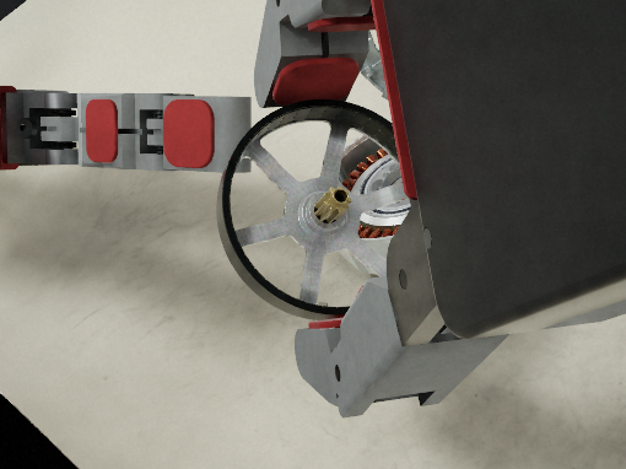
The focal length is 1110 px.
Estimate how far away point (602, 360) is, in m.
0.463
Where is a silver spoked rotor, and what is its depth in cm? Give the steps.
Location: (307, 208)
Edge pixels: (280, 309), (339, 100)
Apparent span = sqrt((339 - 280)^2 + (309 - 100)^2) = 217 px
Real span: about 8.6 cm
Distance = focal length * real span / apparent span = 1110 * 8.6 / 217 = 44.0 cm
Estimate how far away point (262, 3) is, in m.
0.829
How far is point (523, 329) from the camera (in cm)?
26.5
